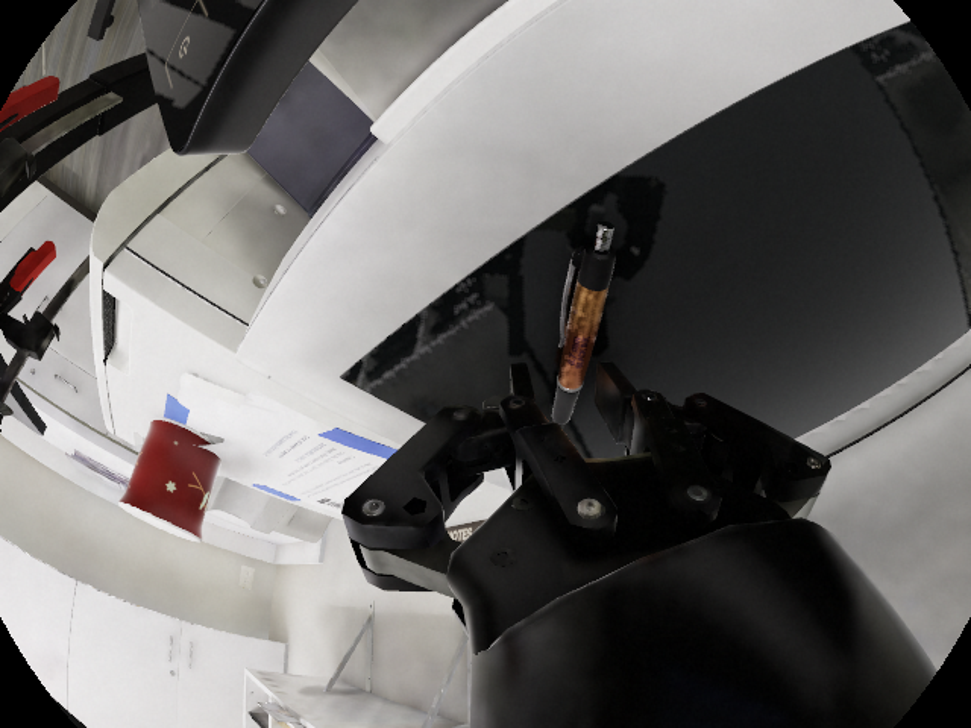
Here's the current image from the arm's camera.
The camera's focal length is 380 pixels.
> What horizontal-and-vertical displacement aligns the gripper with the white paper sheet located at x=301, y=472?
Translate 21.6 centimeters left and 15.0 centimeters down.
> left or right to line up w/ point x=631, y=378?
I'd say right.
> Tell me how far into the scene point x=631, y=378 sits, measured from the camera.
Approximately 18.3 centimeters.
> Camera distance of the white paper sheet?
The depth is 33.1 centimeters.
> Is point x=172, y=299 located on the left relative to the gripper in this image?
Yep
> What's the forward offset of point x=172, y=299 from the fingertips along the tool axis?
1.5 centimeters or so.
